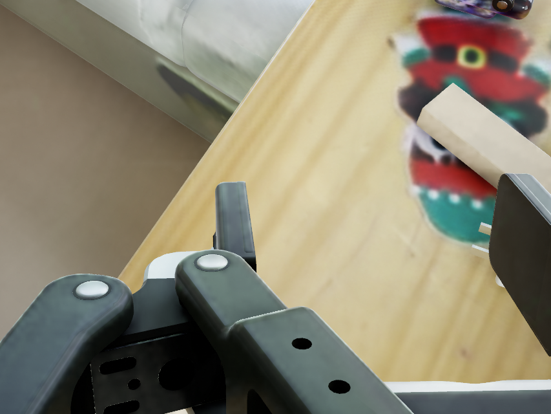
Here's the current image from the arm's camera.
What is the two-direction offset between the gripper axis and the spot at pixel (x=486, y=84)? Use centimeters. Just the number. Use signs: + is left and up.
-10.9, -3.6
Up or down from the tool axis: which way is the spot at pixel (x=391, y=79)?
down
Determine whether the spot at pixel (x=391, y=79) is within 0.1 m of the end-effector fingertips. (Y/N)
N
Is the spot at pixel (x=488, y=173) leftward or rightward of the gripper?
right
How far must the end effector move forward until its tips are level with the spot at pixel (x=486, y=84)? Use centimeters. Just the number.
23.6
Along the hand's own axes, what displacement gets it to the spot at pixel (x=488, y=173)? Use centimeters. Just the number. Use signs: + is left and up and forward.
-9.7, -6.6, 18.5
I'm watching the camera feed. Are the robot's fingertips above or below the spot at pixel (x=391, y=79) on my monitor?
below
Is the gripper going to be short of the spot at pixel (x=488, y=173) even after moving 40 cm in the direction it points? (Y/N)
N
